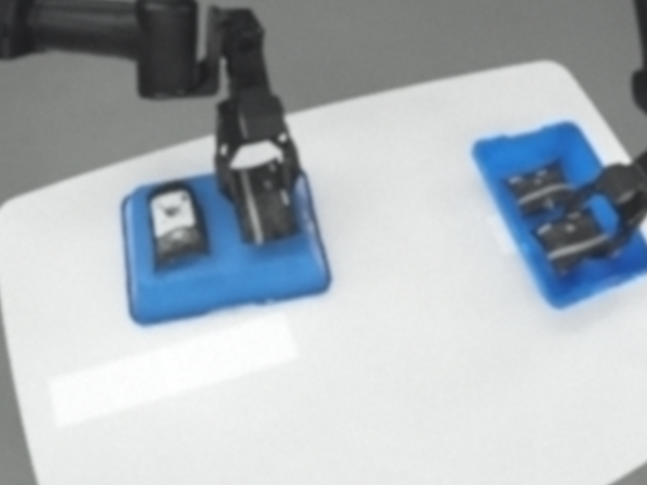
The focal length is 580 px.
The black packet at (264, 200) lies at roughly 0.8 meters from the camera.
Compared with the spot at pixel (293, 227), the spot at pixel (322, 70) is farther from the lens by 1.3 meters.
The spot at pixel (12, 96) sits 2.0 meters from the camera.
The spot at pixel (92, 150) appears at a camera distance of 1.9 meters.
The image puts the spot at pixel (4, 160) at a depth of 1.8 meters.
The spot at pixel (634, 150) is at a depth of 2.0 meters.
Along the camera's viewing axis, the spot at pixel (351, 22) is 2.2 meters out.
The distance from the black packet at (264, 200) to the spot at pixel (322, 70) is 1.4 meters.
